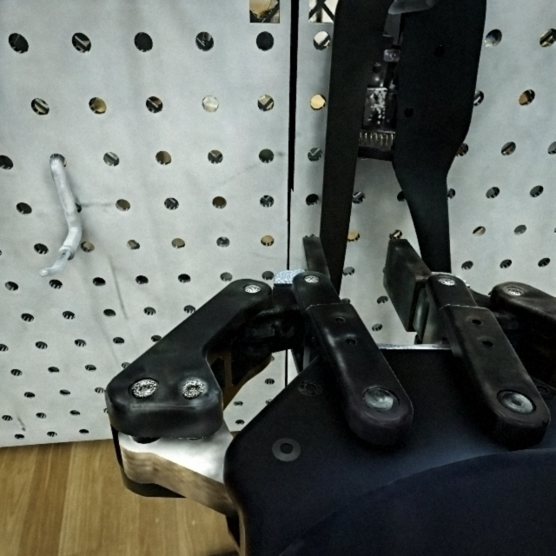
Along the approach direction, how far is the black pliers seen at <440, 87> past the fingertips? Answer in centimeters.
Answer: 1.8 cm
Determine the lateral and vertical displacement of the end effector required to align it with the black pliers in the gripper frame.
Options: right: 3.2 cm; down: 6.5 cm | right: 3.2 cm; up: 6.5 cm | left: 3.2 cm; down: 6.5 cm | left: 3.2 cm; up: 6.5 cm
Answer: right: 3.2 cm; up: 6.5 cm
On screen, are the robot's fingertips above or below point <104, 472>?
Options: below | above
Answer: above
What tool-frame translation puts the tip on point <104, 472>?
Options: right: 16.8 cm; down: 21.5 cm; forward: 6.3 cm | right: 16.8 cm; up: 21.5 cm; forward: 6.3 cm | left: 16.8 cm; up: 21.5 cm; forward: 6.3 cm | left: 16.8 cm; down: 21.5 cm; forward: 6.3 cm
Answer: left: 16.8 cm; down: 21.5 cm; forward: 6.3 cm
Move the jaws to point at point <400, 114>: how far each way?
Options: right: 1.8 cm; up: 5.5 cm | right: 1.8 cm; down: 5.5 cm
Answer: right: 1.8 cm; up: 5.5 cm
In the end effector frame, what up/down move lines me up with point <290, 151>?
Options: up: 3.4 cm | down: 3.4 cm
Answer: up: 3.4 cm
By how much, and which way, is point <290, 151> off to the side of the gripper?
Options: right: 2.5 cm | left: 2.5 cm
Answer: left: 2.5 cm
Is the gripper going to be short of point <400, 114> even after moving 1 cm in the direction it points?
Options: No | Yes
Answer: Yes
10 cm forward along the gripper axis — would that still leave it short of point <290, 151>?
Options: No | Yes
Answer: No
